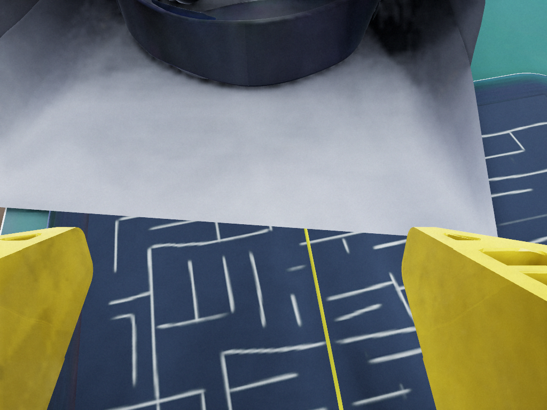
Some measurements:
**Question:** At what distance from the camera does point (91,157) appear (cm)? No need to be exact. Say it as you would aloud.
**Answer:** Twenty-two centimetres.

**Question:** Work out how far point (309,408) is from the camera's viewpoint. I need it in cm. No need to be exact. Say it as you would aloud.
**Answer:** Fourteen centimetres.

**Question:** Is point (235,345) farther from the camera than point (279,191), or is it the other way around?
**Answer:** Point (279,191).

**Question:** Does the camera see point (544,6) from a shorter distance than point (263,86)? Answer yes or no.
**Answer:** No.

